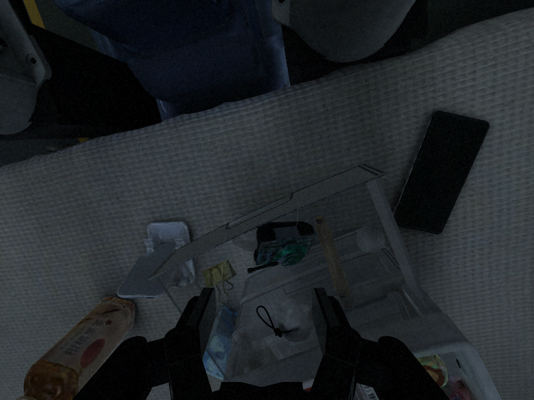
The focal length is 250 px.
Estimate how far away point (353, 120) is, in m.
0.337
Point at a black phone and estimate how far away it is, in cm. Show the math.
Position in the image: (437, 167)
Opposite edges: (417, 230), (462, 115)
Span in the image = √((462 − 417)² + (230 − 115)²) = 123 px
True span ≈ 16.2 cm
Distance from the camera = focal length × true span / span in the image = 250 × 16.2 / 123 = 32.9 cm
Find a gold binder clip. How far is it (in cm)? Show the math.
Position in the image: (218, 273)
Opposite edges: (214, 266), (229, 298)
Span in the image = √((229 − 214)² + (298 − 266)²) = 35 px
True span ≈ 3.6 cm
Distance from the camera = focal length × true span / span in the image = 250 × 3.6 / 35 = 25.7 cm
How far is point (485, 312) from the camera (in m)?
0.401
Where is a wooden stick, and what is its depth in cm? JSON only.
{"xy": [341, 279], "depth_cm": 24.0}
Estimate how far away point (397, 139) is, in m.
0.339
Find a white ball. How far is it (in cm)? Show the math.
Position in the image: (371, 244)
Opposite edges: (370, 225), (370, 252)
Span in the image = 252 − 225 = 27 px
True span ≈ 2.4 cm
Distance from the camera = focal length × true span / span in the image = 250 × 2.4 / 27 = 22.2 cm
